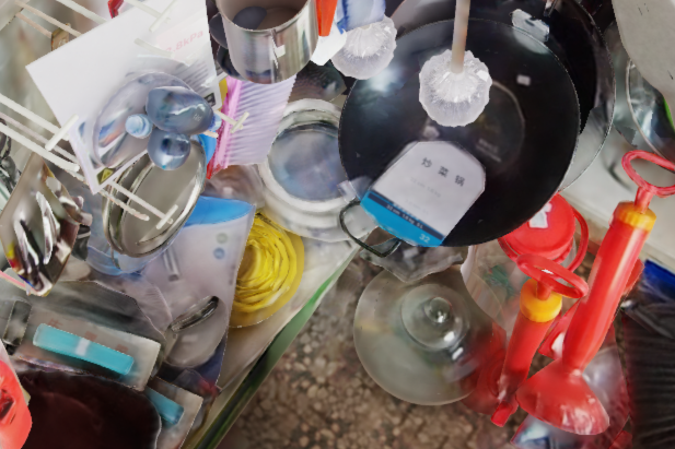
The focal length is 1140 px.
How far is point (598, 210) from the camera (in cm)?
175.5
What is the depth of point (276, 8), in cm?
96.7
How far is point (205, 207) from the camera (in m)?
1.594
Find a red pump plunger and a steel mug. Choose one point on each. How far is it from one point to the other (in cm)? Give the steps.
Red pump plunger: pixel (574, 334), depth: about 163.6 cm
Steel mug: pixel (271, 60), depth: about 89.8 cm
Gap across the image: about 52.6 cm
Depth gap = 163.6 - 89.8 = 73.8 cm
Straight-line distance = sqrt(gap across the image^2 + depth gap^2) = sqrt(52.6^2 + 73.8^2) = 90.6 cm
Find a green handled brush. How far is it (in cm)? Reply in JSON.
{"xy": [461, 90], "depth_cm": 139.5}
